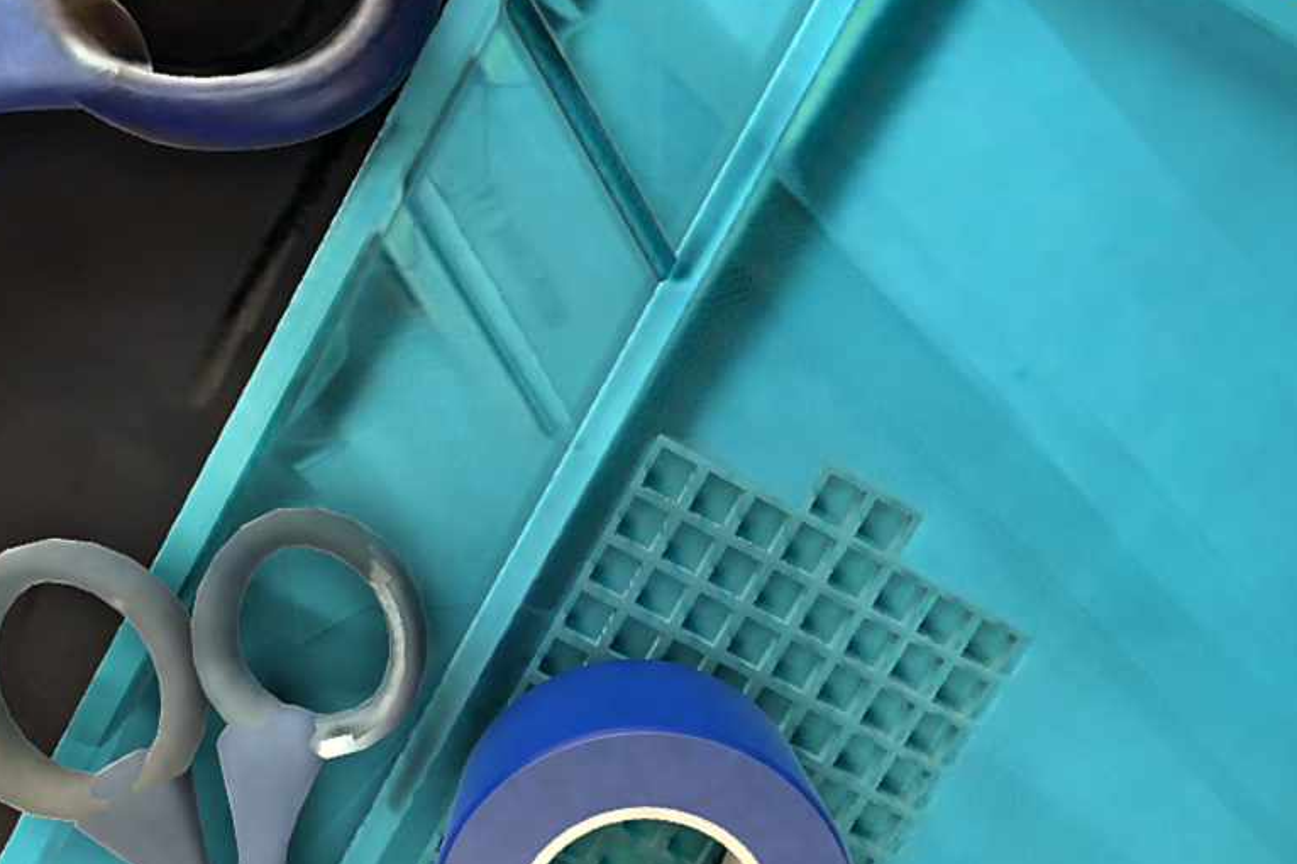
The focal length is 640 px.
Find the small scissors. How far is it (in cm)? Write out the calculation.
Position in the image: (273, 756)
Edge pixels: (59, 819), (326, 509)
Size in the image = √((326 − 59)² + (819 − 509)²) = 409 px
Actual size ≈ 5.2 cm
Distance = focal length × actual size / size in the image = 640 × 5.2 / 409 = 8.1 cm
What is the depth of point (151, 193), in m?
0.094
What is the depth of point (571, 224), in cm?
9.0
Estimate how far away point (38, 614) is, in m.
0.101
